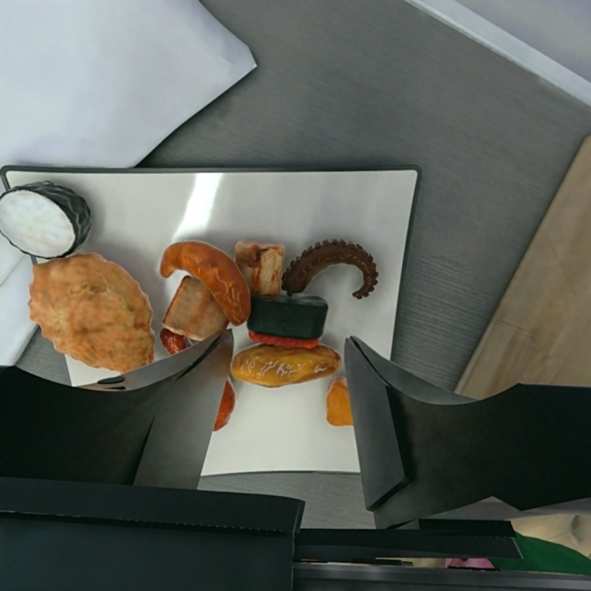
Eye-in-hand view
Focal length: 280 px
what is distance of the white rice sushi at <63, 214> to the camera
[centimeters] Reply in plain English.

The range from the camera to the white rice sushi at <63, 214> is 13.5 centimeters.

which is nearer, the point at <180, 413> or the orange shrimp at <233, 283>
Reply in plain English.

Of the point at <180, 413> and the orange shrimp at <233, 283>, the shallower in depth is the point at <180, 413>.

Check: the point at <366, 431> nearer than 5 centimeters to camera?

Nope

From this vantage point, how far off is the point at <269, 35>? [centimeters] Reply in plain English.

The point at <269, 35> sits 15.4 centimeters from the camera.

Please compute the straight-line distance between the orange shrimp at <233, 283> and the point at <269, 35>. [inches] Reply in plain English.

The distance of the orange shrimp at <233, 283> from the point at <269, 35> is about 5.4 inches.

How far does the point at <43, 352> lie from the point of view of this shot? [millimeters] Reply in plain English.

Seen from the camera, the point at <43, 352> lies at a depth of 195 millimeters.

